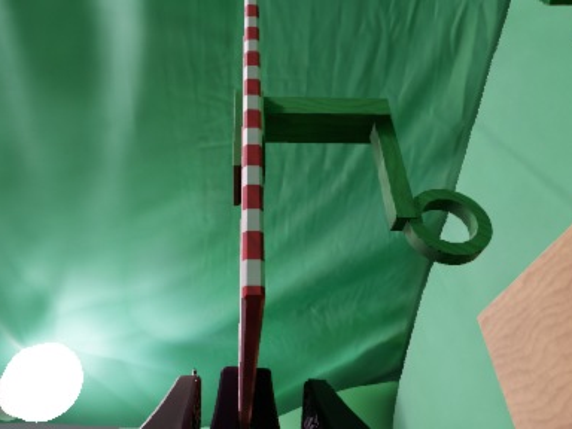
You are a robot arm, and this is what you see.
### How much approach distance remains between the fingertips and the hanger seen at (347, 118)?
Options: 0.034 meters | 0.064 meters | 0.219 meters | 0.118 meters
0.118 meters

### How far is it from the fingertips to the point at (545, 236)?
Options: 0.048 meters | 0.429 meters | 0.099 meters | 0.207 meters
0.429 meters

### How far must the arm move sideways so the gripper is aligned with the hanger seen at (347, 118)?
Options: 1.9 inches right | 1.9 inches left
1.9 inches right

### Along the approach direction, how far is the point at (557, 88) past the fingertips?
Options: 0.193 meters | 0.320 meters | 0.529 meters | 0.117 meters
0.320 meters

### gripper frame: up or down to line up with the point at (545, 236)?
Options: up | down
down

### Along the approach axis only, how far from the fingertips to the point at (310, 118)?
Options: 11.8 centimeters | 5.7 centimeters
11.8 centimeters

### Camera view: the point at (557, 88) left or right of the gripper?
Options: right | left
right

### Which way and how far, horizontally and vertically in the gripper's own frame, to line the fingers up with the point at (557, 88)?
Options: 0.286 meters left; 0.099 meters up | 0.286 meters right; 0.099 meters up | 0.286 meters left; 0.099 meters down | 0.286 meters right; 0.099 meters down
0.286 meters right; 0.099 meters up

